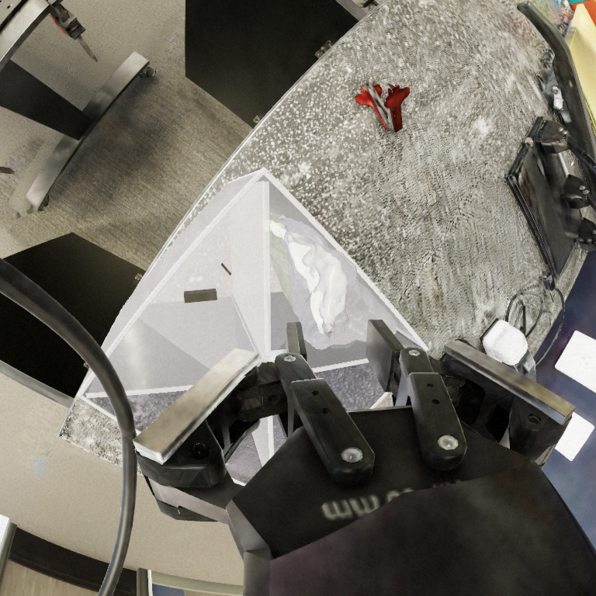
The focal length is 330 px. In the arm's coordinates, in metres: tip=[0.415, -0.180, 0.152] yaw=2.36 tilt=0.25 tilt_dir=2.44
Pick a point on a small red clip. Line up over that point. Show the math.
Small red clip: pixel (389, 119)
Going straight down, the gripper lands at: (279, 283)
Error right in the picture ≈ 0.119 m
Error up in the picture ≈ 0.155 m
Picture right, in the arm's axes = (cos(yaw), sin(yaw)) = (cos(2.36), sin(2.36)) = (-0.710, 0.704)
Picture up, in the arm's axes = (-sin(yaw), cos(yaw)) = (-0.704, -0.710)
Move = error right · picture right + error up · picture up = 0.119 · (-0.710, 0.704) + 0.155 · (-0.704, -0.710) = (-0.194, -0.026) m
Goal = tip + move = (0.415, -0.180) + (-0.194, -0.026) = (0.221, -0.206) m
Length of the move = √((-0.194)² + (-0.026)²) = 0.196 m
Lined up before the move (within 0.02 m)? 0.196 ≥ 0.02, so no
